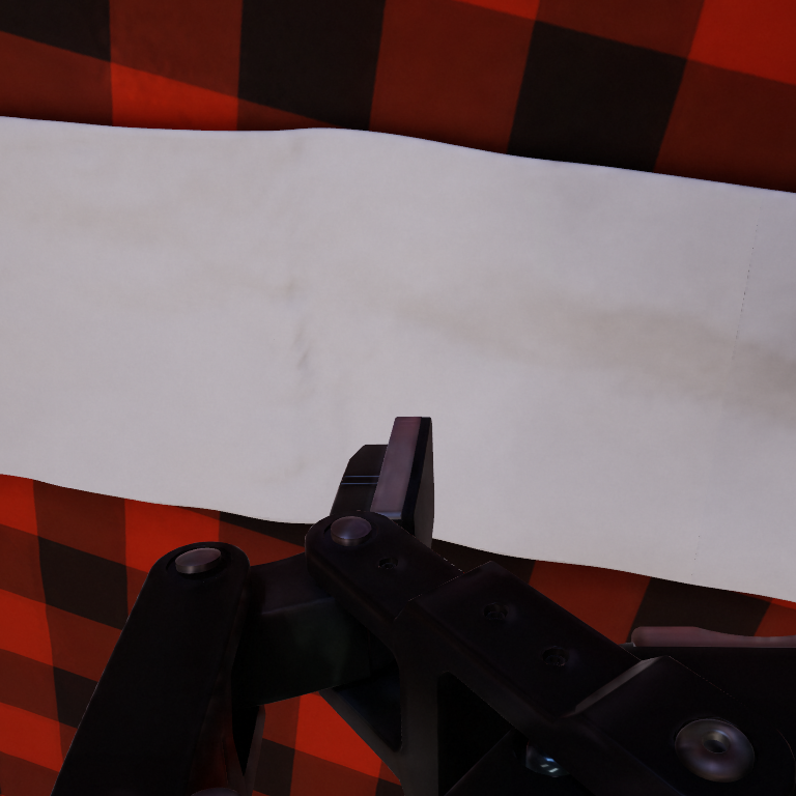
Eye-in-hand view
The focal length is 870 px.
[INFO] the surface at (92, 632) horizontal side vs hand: left
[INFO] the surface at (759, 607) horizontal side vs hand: right
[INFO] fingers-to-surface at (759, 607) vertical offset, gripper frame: 0.11 m down
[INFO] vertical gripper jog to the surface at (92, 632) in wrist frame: 0.17 m down
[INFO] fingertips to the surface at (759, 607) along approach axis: 0.09 m
